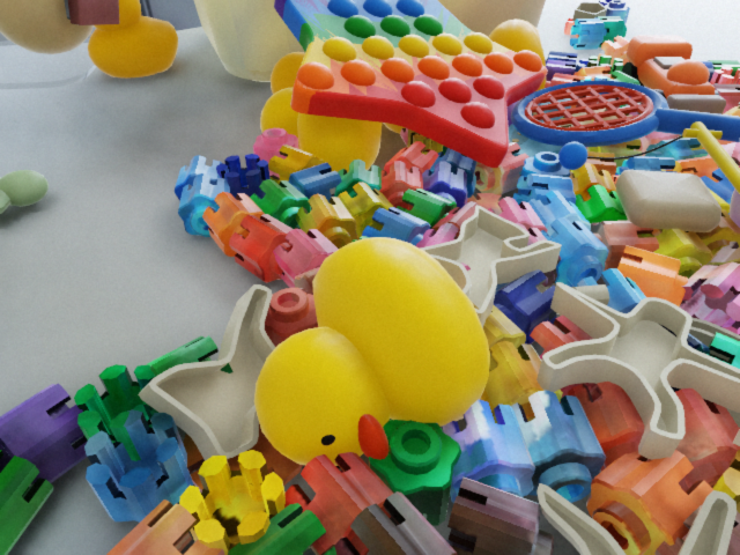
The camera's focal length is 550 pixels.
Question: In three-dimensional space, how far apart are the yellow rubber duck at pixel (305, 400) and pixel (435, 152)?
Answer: 13.6 centimeters

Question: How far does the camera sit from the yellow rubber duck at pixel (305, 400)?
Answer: 10.7 centimeters

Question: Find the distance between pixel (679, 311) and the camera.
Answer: 13.0 centimeters

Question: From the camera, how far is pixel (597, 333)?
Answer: 13.3 centimeters

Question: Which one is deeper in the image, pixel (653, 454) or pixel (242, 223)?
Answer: Pixel (242, 223)

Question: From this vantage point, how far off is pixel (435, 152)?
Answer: 21.5 centimeters

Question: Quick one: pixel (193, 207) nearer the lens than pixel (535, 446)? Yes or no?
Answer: No

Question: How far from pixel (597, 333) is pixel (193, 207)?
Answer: 13.5 centimeters

